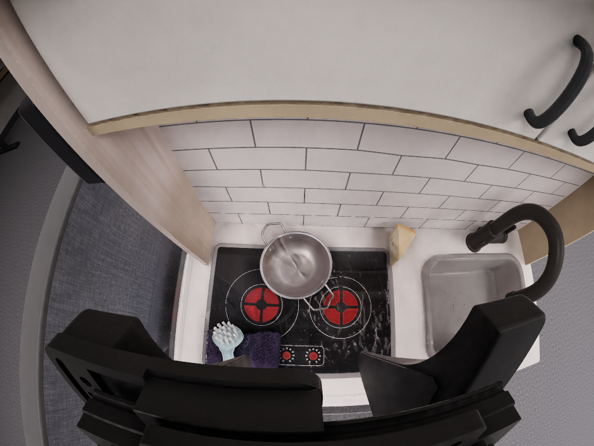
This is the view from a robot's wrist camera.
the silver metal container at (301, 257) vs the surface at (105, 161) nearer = the surface at (105, 161)
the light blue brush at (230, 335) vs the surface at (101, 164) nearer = the surface at (101, 164)
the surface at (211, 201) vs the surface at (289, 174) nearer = the surface at (289, 174)
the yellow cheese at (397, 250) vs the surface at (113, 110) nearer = the surface at (113, 110)
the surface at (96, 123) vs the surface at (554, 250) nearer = the surface at (96, 123)
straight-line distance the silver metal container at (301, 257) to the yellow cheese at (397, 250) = 14.2 cm
